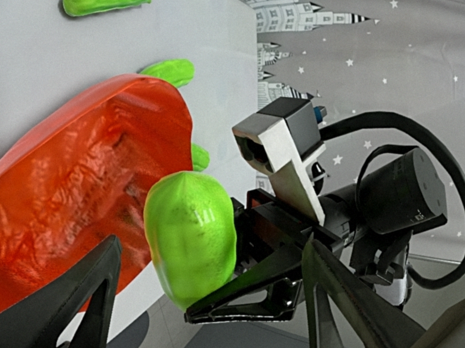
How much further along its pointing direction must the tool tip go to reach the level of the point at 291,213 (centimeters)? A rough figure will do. Approximately 6 cm.
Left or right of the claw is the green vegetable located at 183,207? Left.
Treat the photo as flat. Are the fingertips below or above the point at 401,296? The fingertips appear above the point at 401,296 in the photo.
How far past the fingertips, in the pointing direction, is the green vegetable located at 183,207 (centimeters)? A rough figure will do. 1 cm from the fingertips.
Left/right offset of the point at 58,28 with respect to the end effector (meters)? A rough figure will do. My estimate is 0.17 m left.
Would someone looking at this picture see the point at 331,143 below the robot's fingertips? No.
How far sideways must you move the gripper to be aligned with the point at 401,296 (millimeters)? It's 316 mm right.
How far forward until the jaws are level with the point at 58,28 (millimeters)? Something like 178 mm.
